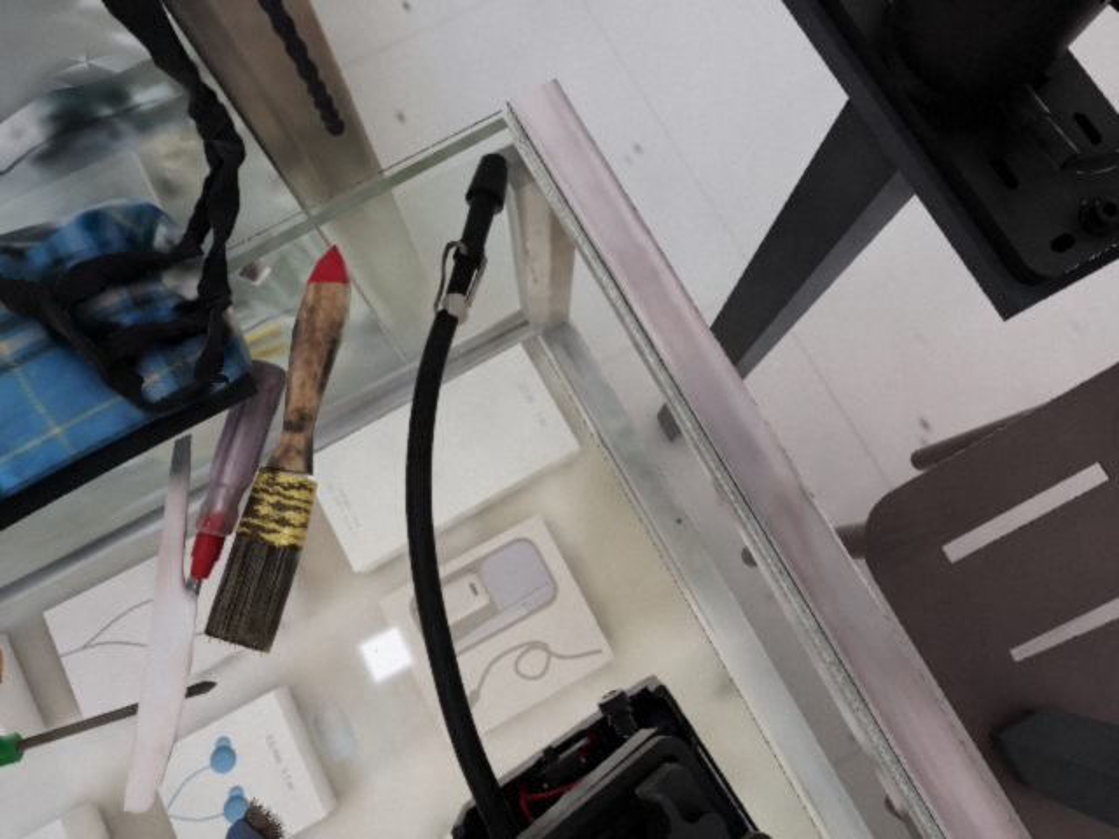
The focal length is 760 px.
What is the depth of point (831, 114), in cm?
115.7
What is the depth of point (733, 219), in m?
1.12
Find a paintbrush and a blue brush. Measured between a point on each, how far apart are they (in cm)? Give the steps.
Paintbrush: at (242, 586), depth ≈ 28.0 cm
Blue brush: at (245, 829), depth ≈ 26.5 cm
Offset across the image ≈ 8.1 cm
Depth offset = 28.0 - 26.5 = 1.5 cm
Total distance = √(offset across the image² + depth offset²) = √(8.1² + 1.5²) = 8.2 cm
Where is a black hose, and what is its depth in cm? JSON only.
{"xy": [453, 712], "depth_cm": 25.2}
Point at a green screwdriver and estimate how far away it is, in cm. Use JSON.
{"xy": [11, 754], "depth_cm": 26.7}
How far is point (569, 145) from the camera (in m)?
0.33
